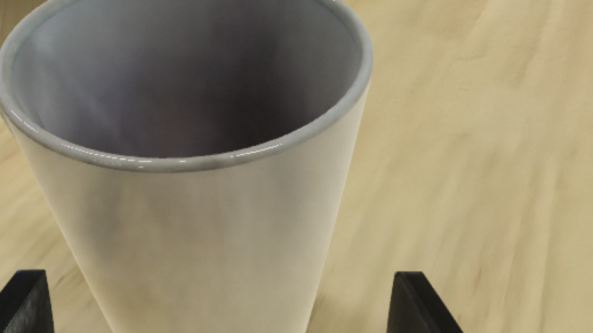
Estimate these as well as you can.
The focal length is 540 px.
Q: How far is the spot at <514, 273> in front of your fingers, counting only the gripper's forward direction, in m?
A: 0.069 meters.
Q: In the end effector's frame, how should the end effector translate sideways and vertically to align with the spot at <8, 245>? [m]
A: 0.099 meters to the left and 0.035 meters down.
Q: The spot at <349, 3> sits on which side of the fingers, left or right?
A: Right.
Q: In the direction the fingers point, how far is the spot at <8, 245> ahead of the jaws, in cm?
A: 8.9 centimeters.
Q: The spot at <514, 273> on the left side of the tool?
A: No.
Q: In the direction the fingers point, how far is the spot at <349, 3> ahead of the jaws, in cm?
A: 28.7 centimeters.
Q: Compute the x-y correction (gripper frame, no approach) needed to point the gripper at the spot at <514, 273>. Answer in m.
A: 0.121 meters to the right and 0.039 meters down.
